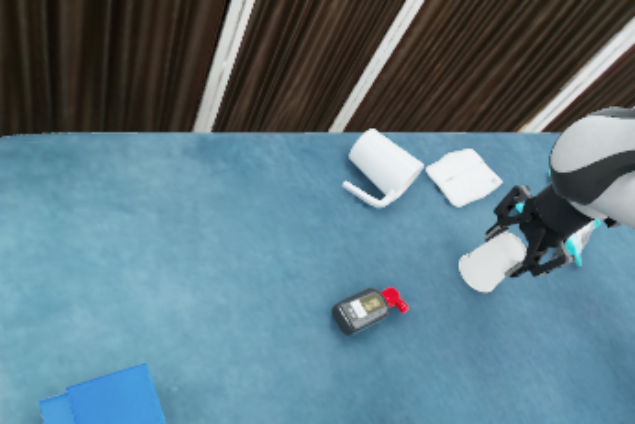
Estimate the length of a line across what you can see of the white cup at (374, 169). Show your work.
Actual size ≈ 12.2 cm
Edge pixels: (350, 152), (404, 190)
Apparent size = √((404 - 350)² + (190 - 152)²) = 66 px
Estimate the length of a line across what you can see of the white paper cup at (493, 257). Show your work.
Actual size ≈ 10.6 cm
Edge pixels: (467, 282), (516, 236)
Apparent size = √((516 - 467)² + (282 - 236)²) = 67 px
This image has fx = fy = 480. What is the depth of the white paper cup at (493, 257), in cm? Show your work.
Depth = focal length × actual size / apparent size = 480 × 10.6 / 67 = 75.9 cm
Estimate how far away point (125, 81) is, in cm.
111.5
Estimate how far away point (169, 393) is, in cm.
53.3
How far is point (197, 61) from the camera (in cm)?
109.0
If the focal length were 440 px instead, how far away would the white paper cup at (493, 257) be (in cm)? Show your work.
Depth = focal length × actual size / apparent size = 440 × 10.6 / 67 = 69.6 cm
